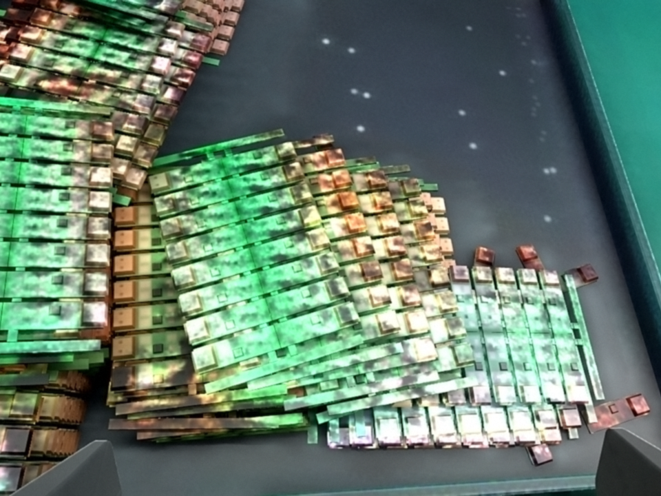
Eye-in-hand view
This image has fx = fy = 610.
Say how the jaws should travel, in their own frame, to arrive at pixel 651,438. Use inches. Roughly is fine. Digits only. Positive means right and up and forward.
(5, -4, 5)

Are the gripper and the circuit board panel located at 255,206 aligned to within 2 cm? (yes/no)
no

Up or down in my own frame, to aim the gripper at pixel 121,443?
down

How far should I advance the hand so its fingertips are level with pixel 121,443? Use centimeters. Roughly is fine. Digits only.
10

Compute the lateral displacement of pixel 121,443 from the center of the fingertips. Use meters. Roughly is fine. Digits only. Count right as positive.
-0.09

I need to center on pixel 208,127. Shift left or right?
left

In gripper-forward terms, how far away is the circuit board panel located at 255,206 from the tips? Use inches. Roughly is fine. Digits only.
6

